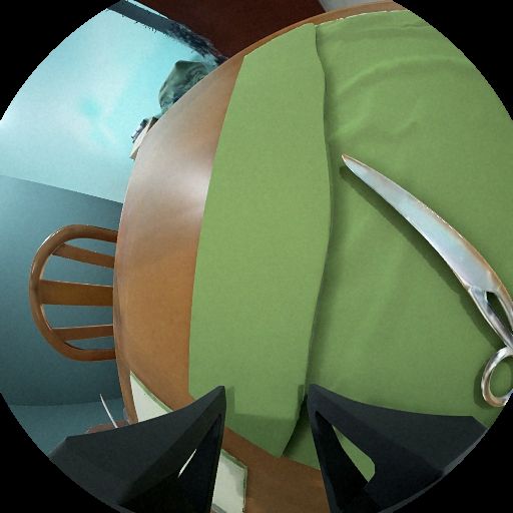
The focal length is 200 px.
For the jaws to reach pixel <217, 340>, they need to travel 4 cm to the left, 0 cm up and 7 cm forward.
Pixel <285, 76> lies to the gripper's right.
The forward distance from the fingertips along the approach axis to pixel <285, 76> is 6 cm.
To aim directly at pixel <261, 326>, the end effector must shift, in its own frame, up.
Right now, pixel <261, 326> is 5 cm from the gripper tips.
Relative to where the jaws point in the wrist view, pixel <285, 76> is 24 cm up.
